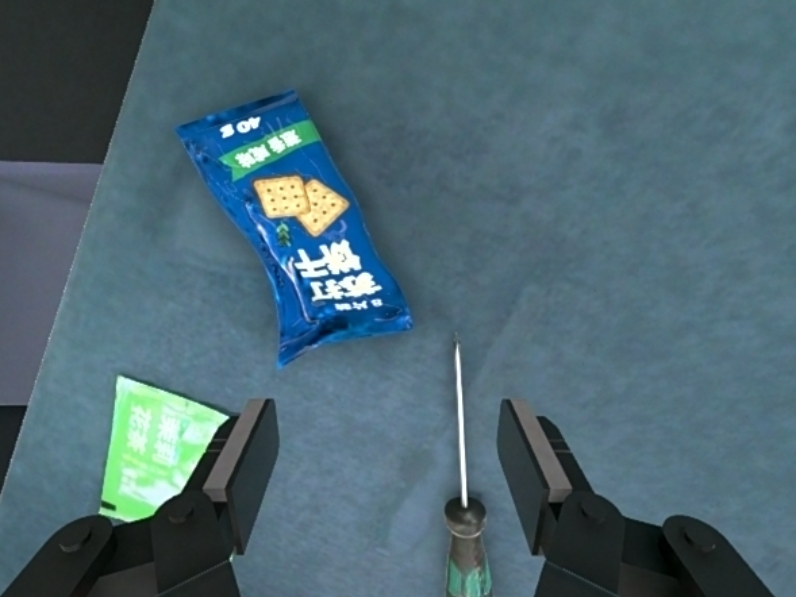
From the end effector fingertips to the blue cookie pack at 275,196 it is 10 cm.
The green handled screwdriver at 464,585 sits 15 cm from the gripper's fingertips.
Viewed through the wrist-mounted camera, point 65,76 is displaced vertically from the gripper's boresight by 12 cm up.
The side-to-side move that centers the gripper on point 65,76 is 20 cm to the left.
From where the picture was taken, point 65,76 is about 26 cm away.
